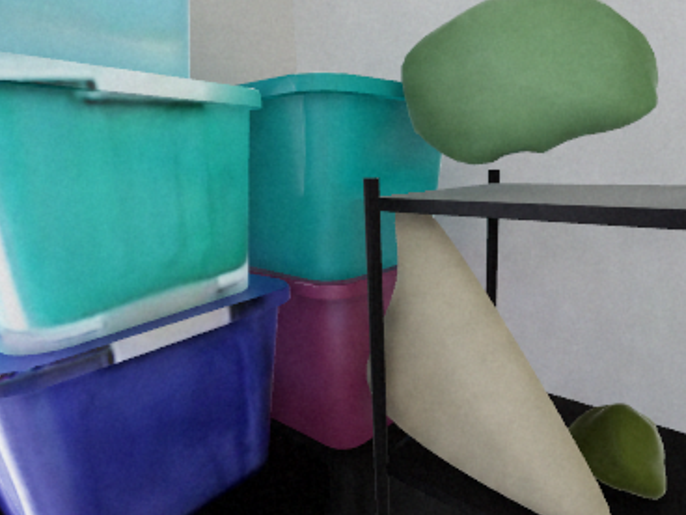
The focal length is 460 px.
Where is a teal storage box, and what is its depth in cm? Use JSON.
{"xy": [30, 217], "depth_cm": 42.9}
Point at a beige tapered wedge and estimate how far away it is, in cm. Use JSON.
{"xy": [470, 413], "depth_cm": 57.7}
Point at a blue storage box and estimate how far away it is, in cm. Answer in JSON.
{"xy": [140, 413], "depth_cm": 53.7}
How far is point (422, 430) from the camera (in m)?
0.652
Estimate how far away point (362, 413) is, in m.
0.779
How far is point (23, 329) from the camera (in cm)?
45.1
